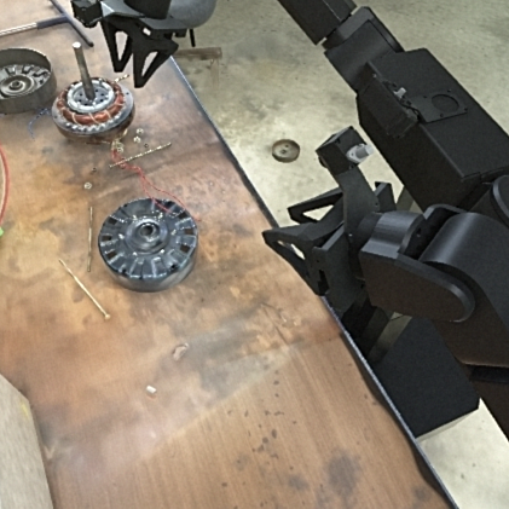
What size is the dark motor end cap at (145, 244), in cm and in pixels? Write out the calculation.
True span ≈ 13.9 cm
Edge pixels: (97, 244), (198, 244)
Span in pixels = 198 - 97 = 101 px
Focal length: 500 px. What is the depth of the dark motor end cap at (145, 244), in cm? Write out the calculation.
Depth = focal length * true span / span in pixels = 500 * 13.9 / 101 = 68.8 cm
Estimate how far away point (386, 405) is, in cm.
63.6
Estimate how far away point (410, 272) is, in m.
0.341
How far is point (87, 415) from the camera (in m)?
0.604
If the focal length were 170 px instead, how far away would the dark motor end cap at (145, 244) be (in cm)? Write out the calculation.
Depth = focal length * true span / span in pixels = 170 * 13.9 / 101 = 23.4 cm
